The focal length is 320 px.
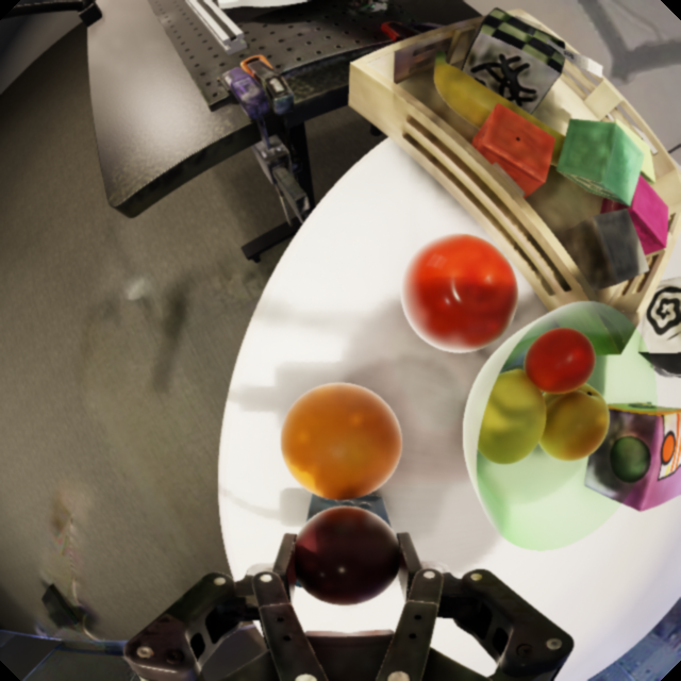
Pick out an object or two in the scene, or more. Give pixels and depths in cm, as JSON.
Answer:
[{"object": "small red fruit", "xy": [562, 374], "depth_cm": 15.9}, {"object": "red toy tomato", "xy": [465, 292], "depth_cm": 15.6}, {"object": "dark red toy plum", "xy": [345, 538], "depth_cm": 12.4}, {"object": "orange sphere", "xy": [338, 460], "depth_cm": 15.0}, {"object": "green block", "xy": [593, 151], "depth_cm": 16.7}]

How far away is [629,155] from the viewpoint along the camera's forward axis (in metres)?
0.15

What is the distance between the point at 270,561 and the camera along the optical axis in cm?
21.9

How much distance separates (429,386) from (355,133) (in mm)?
1516

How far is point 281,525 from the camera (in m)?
0.22

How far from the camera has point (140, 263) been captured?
4.267ft

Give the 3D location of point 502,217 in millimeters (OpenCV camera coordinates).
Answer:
(116, -88, 199)

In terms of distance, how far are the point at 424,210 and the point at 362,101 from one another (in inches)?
4.27

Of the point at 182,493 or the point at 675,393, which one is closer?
the point at 675,393

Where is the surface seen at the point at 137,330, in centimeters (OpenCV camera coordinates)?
(-93.8, -4.7, 128.7)

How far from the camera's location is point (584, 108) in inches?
9.17

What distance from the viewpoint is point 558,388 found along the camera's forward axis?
0.17 metres

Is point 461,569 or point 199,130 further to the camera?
point 199,130

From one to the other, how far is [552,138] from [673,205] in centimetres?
21.6

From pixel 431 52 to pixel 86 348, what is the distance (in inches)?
69.74

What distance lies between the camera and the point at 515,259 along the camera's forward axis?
0.726 ft

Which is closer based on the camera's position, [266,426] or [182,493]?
[266,426]

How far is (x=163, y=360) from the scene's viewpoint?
128.3 centimetres
